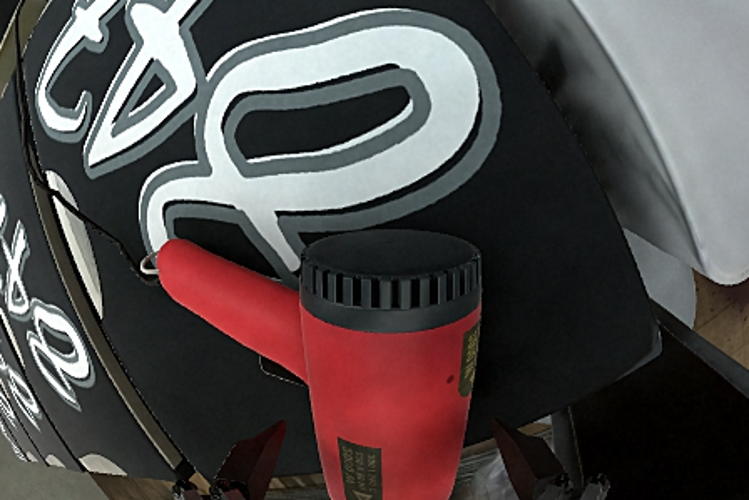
To point right at point x=519, y=341, I need to shift 3 inches to the right and 1 inch up.
Aligning the TCP with point x=258, y=17 requires a shift to the left.
The gap from the gripper tips to point x=667, y=250 is around 8 inches.
